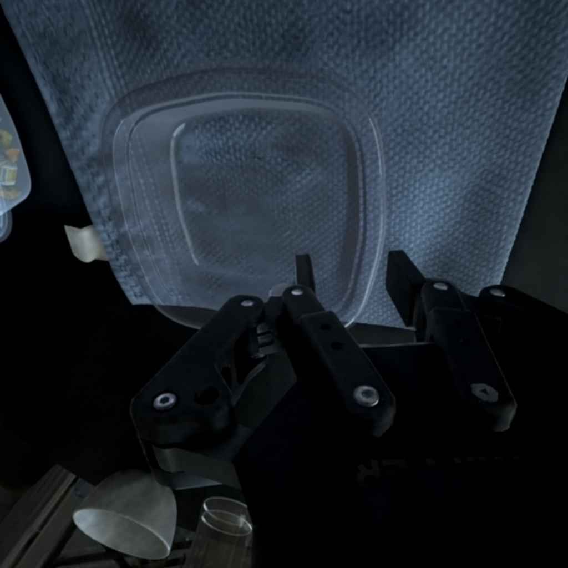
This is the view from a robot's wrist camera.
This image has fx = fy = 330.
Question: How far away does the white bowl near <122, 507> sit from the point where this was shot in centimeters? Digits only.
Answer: 47.5

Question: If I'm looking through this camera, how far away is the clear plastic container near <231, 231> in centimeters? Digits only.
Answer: 27.2

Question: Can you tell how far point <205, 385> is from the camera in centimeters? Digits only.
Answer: 8.4

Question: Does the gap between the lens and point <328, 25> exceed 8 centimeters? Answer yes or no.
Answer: Yes.

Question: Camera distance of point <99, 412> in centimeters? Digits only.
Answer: 49.0

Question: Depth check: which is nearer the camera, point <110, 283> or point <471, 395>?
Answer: point <471, 395>

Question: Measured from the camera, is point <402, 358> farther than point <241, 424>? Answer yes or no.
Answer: No.

